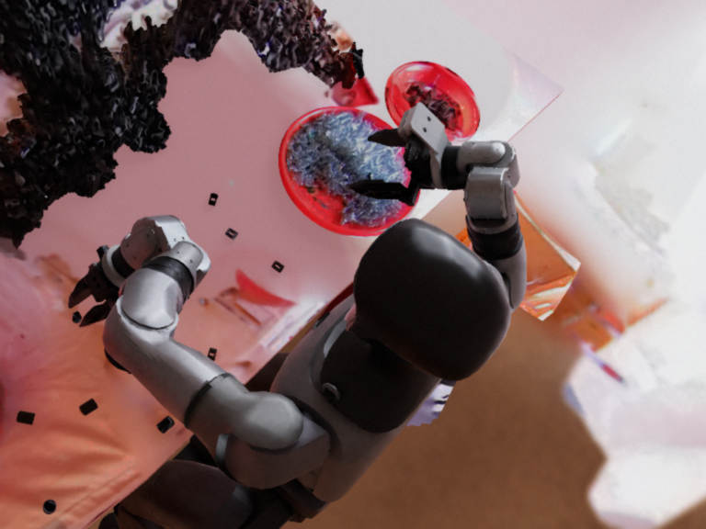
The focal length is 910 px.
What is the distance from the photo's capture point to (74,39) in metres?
1.378

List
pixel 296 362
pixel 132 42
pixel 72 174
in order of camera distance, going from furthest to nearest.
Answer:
1. pixel 132 42
2. pixel 72 174
3. pixel 296 362

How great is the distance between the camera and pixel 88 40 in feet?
4.541

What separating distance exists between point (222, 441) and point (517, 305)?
1.465ft

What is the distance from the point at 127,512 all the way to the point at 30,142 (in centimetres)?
60.7

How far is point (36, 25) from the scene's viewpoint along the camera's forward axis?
1.348 m

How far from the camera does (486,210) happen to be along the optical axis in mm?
1093

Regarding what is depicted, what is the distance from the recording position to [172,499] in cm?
125.2

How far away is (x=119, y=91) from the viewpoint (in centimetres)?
131.6

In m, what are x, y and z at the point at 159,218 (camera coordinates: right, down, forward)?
(-0.228, -0.055, 1.074)

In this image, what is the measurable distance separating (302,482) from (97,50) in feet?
2.425

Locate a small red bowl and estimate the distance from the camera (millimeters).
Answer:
[417,74], 1555 millimeters

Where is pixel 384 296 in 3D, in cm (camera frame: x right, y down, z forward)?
(2.6, 2.6, 74.8)

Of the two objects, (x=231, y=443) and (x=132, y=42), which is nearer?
(x=231, y=443)

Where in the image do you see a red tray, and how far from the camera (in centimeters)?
[317,210], 138.8 centimeters

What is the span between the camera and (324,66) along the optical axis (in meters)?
1.492

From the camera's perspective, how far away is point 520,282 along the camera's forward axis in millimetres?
1158

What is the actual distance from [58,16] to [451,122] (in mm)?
647

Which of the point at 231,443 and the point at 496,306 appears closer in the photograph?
the point at 496,306
